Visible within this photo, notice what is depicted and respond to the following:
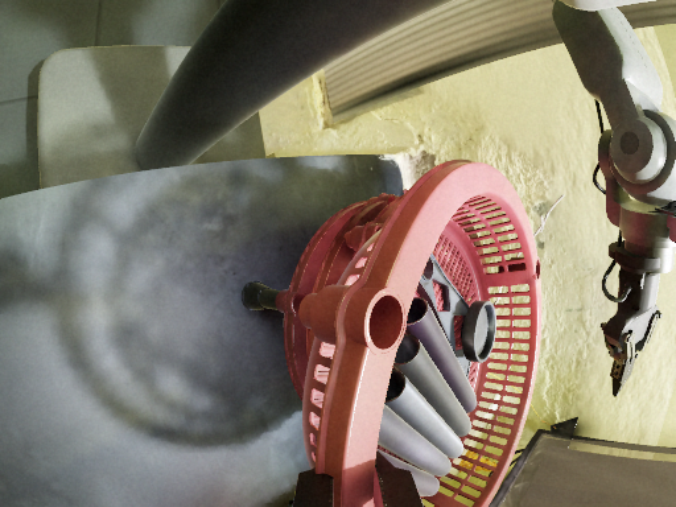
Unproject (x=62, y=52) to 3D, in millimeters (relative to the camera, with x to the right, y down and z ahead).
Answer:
(-605, -443, 465)

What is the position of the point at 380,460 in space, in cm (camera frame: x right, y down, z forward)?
(1.8, 8.7, 12.2)

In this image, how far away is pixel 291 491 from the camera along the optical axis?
1.394 feet

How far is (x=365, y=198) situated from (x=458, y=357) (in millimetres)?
329

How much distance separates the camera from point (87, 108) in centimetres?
52.8

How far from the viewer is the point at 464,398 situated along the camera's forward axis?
26.5 centimetres

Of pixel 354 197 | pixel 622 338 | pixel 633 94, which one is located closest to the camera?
pixel 633 94

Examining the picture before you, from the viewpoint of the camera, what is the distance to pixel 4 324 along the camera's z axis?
0.670 ft

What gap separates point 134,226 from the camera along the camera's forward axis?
306 millimetres

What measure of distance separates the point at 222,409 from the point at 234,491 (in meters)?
0.132

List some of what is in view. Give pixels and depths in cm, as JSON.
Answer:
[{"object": "pink basket", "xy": [363, 303], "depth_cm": 11.5}, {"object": "black round cap", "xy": [473, 333], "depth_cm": 25.4}, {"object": "dark tube", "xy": [395, 427], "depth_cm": 18.8}]

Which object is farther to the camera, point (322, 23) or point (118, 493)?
point (118, 493)

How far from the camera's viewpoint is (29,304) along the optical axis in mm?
226

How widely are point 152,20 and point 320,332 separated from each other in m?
1.212

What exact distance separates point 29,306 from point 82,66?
1.964 feet

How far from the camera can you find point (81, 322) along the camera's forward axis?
263 mm

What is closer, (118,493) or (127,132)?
(118,493)

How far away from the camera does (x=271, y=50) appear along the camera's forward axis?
254mm
